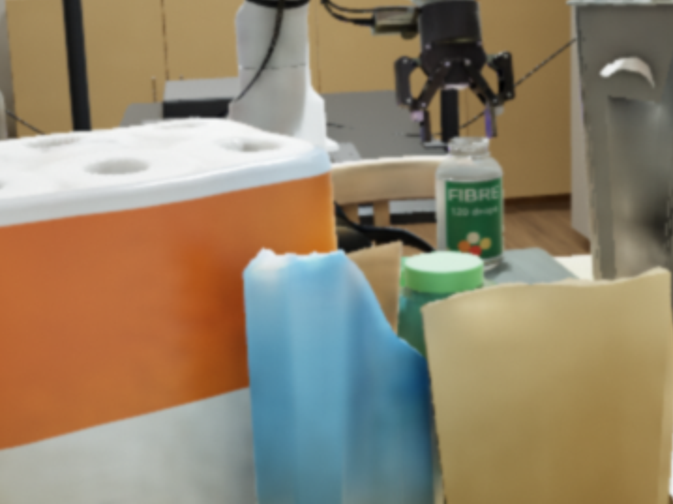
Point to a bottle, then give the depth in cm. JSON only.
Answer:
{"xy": [465, 182], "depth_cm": 169.9}

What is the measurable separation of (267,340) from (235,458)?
0.12m

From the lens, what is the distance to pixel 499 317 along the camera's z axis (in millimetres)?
953

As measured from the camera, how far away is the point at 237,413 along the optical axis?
3.332 ft

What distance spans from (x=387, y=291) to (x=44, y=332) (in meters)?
0.25

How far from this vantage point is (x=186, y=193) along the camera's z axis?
0.96 metres

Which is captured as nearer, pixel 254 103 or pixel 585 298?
pixel 585 298

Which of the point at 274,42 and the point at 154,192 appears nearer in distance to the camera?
the point at 154,192

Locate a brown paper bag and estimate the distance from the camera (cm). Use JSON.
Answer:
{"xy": [548, 368], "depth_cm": 95.8}

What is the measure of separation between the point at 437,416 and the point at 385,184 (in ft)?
3.39

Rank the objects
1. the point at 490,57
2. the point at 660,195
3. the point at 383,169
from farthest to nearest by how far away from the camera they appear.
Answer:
1. the point at 383,169
2. the point at 490,57
3. the point at 660,195

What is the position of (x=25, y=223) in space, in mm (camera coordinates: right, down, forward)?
(-198, -18, 900)

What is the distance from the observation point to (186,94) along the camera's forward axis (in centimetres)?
291.0

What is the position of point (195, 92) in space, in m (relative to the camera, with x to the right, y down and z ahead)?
(-0.290, -0.329, 2.930)

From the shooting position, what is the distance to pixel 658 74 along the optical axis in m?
1.43

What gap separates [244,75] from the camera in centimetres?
216.3

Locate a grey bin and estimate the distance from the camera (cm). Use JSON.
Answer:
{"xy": [662, 199], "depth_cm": 145.8}

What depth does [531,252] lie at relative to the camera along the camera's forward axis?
5.993 feet

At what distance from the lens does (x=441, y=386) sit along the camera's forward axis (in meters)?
0.97

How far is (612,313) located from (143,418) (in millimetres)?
321
